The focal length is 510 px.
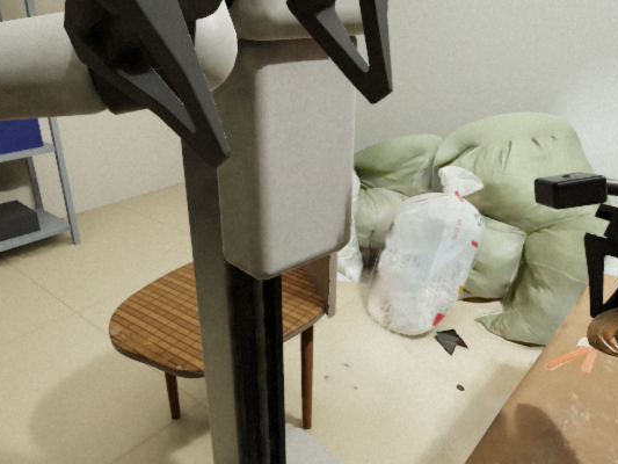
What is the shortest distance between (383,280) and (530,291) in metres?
0.53

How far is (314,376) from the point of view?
5.542ft

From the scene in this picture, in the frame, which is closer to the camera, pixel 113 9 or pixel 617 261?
pixel 113 9

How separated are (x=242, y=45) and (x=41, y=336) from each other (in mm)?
1764

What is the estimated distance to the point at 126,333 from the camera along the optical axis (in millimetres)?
1178

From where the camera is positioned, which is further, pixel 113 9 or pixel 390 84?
pixel 390 84

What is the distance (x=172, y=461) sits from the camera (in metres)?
1.36

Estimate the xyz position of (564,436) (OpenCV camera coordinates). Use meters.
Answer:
(0.261, 0.210, 0.529)

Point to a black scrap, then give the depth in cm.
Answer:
[452,335], 190.4 cm

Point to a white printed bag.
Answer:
[421,226]

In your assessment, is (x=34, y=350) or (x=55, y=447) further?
(x=34, y=350)

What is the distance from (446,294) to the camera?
1.87m

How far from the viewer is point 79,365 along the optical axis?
5.651 ft

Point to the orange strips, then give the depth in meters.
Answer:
[586, 365], 0.633 meters

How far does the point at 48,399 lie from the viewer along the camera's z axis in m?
1.57

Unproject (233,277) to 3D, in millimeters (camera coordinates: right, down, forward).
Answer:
(-110, 67, 734)

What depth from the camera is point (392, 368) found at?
5.687 ft

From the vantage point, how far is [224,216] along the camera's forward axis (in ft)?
2.04

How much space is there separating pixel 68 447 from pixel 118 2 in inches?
60.49

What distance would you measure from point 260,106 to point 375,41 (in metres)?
0.31
